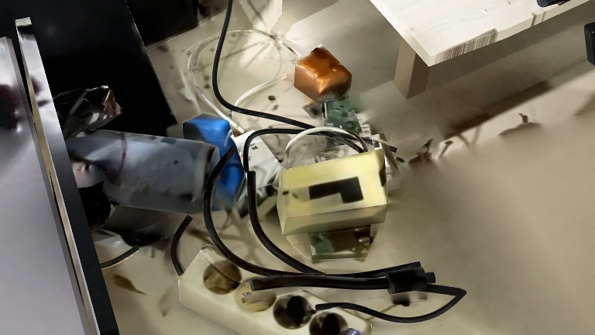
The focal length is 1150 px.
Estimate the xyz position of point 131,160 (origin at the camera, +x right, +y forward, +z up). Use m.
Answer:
(-0.178, 1.234, 0.008)

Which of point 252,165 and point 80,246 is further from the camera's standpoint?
point 252,165

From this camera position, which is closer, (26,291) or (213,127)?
(26,291)

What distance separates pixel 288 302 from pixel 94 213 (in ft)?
0.764

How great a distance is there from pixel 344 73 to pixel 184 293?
1.148ft

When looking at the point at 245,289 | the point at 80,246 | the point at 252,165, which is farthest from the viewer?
the point at 252,165

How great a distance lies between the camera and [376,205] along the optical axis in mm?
1267

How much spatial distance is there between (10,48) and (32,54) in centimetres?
2.6

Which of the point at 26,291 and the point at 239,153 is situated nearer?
the point at 26,291

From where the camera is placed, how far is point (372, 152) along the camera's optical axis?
127.6cm

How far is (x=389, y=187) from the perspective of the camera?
133.3cm

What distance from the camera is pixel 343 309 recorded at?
1192mm

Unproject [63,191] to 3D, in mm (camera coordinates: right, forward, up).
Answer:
(-167, 824, -17)

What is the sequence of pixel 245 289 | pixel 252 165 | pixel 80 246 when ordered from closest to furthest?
pixel 80 246, pixel 245 289, pixel 252 165

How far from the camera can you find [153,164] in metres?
1.231

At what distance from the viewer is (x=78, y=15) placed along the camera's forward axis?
50.58 inches

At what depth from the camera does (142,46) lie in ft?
4.407

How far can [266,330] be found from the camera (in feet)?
3.869

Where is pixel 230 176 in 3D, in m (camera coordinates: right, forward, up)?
(-0.075, 1.286, -0.010)

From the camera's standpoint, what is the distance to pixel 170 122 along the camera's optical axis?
4.513 feet

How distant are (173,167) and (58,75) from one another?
17.3 cm

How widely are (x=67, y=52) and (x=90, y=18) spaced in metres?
0.048

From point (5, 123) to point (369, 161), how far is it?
0.498 meters
